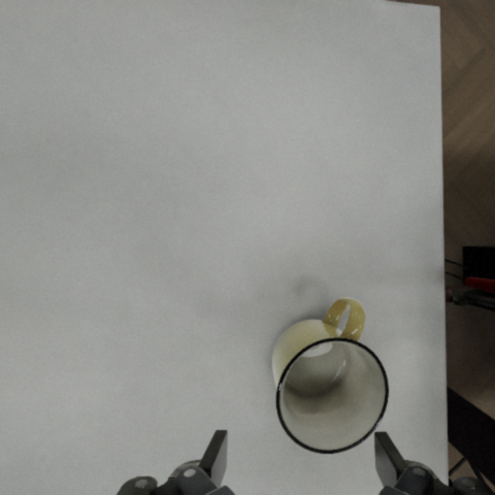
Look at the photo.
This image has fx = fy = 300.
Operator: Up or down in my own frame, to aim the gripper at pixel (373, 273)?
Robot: up
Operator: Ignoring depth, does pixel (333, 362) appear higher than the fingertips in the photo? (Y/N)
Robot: Y
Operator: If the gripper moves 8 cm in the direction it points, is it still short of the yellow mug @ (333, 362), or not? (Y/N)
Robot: Y
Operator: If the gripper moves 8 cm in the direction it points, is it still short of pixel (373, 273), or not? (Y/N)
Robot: Y
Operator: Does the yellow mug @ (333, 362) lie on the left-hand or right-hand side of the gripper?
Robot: right
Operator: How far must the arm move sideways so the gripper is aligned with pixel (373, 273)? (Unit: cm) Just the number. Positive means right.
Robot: 9.1
